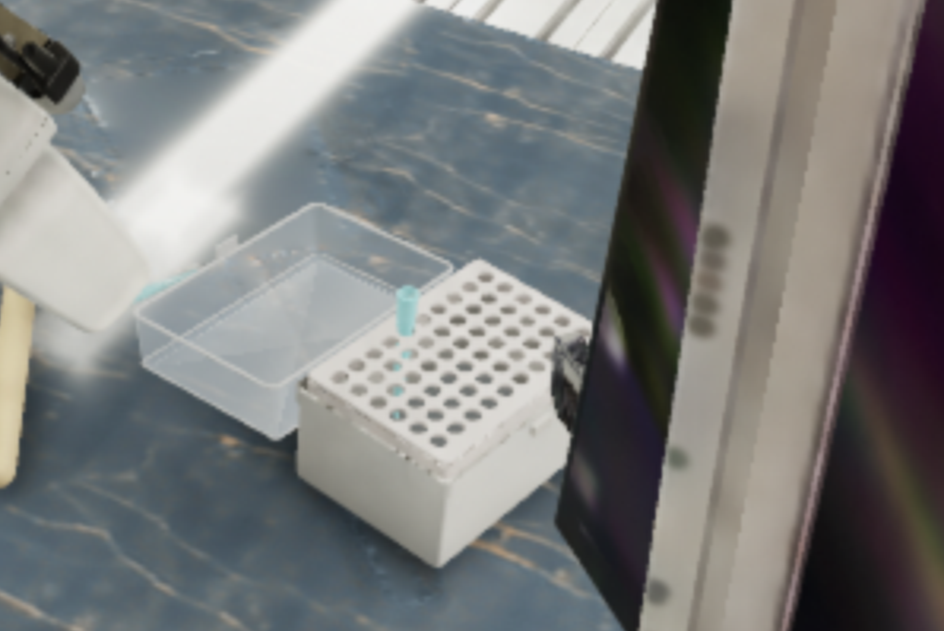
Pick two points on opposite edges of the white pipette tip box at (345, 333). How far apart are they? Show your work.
Real size ≈ 18.9 cm
Edges: (216, 247), (554, 472)
Size in pixels = √((554 − 216)² + (472 − 247)²) = 406 px
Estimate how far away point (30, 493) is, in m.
0.806
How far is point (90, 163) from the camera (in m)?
0.996
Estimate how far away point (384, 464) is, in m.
0.779
